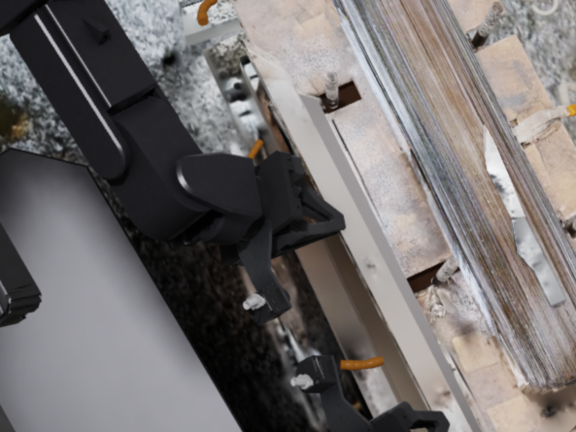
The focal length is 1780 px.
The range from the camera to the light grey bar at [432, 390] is 156 centimetres.
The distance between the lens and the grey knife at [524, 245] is 158 centimetres.
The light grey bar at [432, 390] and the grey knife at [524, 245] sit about 15 centimetres from each other.
